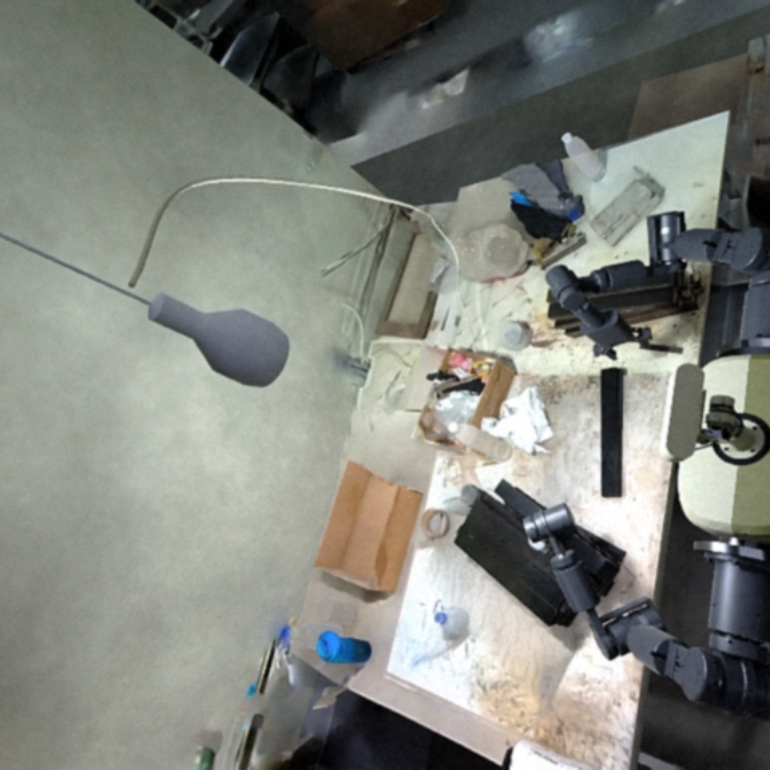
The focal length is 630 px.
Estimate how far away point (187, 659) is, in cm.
220.4
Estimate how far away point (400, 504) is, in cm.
222.4
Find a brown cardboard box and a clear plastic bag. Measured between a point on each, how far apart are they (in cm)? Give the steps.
Brown cardboard box: pixel (361, 536), depth: about 243.6 cm
Clear plastic bag: pixel (473, 251), depth: about 231.5 cm
Offset across the image: about 115.3 cm
Depth offset = 243.6 - 231.5 = 12.1 cm
Distance = sqrt(offset across the image^2 + depth offset^2) = sqrt(115.3^2 + 12.1^2) = 115.9 cm
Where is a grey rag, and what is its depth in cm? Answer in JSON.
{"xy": [530, 181], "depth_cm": 239.7}
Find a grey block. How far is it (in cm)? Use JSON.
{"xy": [623, 221], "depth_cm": 204.5}
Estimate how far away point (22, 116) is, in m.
1.856
